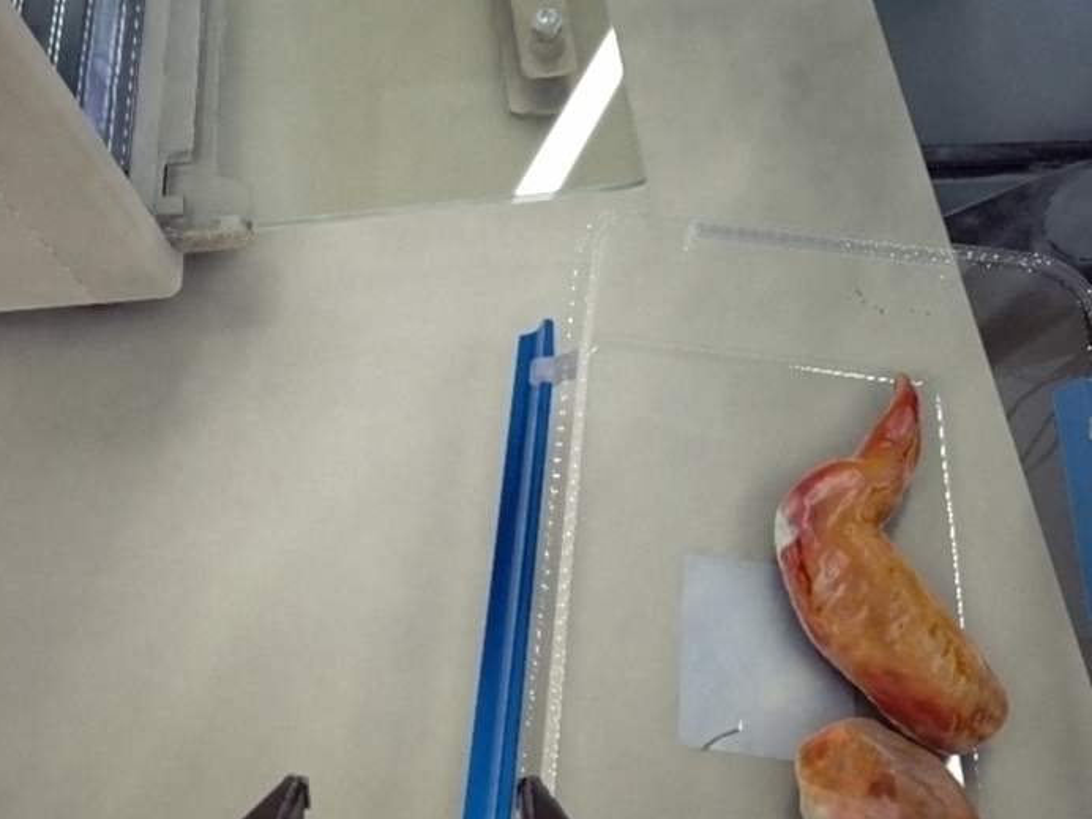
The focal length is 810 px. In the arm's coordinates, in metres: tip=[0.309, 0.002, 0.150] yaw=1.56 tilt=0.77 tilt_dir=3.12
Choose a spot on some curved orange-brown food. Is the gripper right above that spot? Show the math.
Curved orange-brown food: pixel (854, 573)
Going straight down, the gripper lands at: (448, 756)
Offset right in the image ≈ 0.103 m
Offset up in the image ≈ 0.042 m
Image right, in the arm's axes = (cos(yaw), sin(yaw)) = (cos(1.56), sin(1.56)) = (0.011, 1.000)
Image up, in the arm's axes = (-sin(yaw), cos(yaw)) = (-1.000, 0.011)
Move = offset right · image right + offset up · image up = 0.103 · (0.011, 1.000) + 0.042 · (-1.000, 0.011) = (-0.041, 0.103) m
Target = tip + move = (0.309, 0.002) + (-0.041, 0.103) = (0.268, 0.105) m
Length of the move = √((-0.041)² + 0.103²) = 0.111 m
Lined up (within 0.02 m)? 0.111 ≥ 0.02, so no
